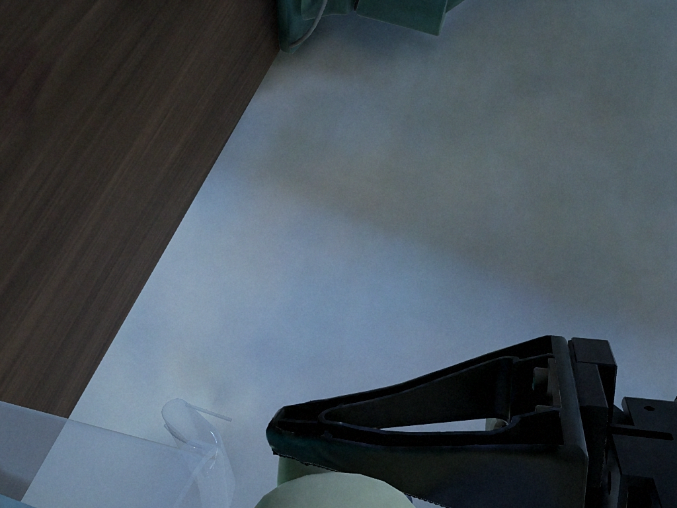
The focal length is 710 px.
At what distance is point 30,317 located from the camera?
1.120ft

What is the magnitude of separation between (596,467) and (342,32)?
0.453m

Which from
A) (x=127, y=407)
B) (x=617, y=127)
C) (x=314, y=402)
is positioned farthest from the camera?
(x=617, y=127)

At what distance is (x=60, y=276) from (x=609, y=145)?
37.0cm

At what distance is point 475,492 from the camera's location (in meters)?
0.141

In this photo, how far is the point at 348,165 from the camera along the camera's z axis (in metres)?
0.497

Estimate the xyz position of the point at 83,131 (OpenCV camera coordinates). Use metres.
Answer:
(-0.119, -0.057, 0.328)

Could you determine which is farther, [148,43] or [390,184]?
[390,184]

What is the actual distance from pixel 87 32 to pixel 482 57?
317mm

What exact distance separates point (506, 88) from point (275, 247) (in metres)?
0.208

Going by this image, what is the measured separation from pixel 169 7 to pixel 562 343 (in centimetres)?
27.4

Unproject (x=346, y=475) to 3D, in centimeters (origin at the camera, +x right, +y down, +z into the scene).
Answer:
(0.1, 3.8, 12.1)

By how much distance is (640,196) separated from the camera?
479mm

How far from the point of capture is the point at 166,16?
0.361 metres

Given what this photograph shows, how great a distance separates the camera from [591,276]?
457 millimetres

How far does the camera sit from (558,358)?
0.170 m

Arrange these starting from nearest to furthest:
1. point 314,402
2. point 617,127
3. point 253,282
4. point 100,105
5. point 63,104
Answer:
point 314,402, point 63,104, point 100,105, point 253,282, point 617,127

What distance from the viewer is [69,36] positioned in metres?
0.295

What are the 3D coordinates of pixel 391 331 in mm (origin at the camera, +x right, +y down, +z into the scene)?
(33, 49, 447)

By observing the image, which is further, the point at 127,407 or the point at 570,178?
the point at 570,178

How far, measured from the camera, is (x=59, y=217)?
33.5 cm

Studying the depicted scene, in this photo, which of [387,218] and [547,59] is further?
[547,59]

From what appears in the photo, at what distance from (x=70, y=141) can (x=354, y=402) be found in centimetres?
20.7
